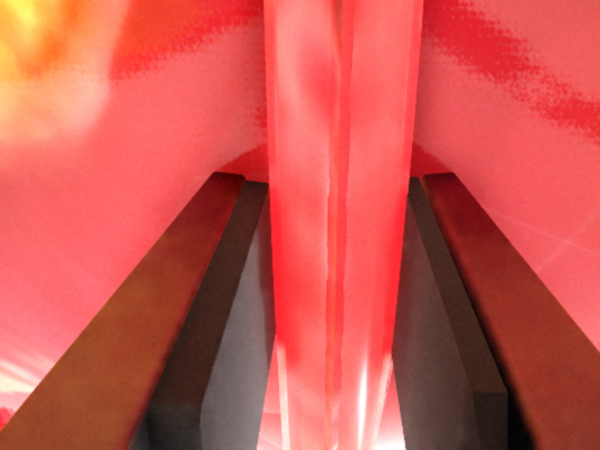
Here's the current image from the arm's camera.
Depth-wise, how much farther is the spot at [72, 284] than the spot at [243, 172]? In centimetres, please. Around 2.1 centimetres.
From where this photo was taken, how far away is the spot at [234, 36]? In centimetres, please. Around 6.1 centimetres.
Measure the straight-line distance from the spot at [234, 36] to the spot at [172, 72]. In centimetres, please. Around 0.9 centimetres.
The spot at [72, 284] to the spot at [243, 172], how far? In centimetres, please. Around 3.8 centimetres.
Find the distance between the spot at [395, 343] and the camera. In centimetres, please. Around 7.0 centimetres.
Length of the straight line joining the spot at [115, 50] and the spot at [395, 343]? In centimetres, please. Around 4.9 centimetres.
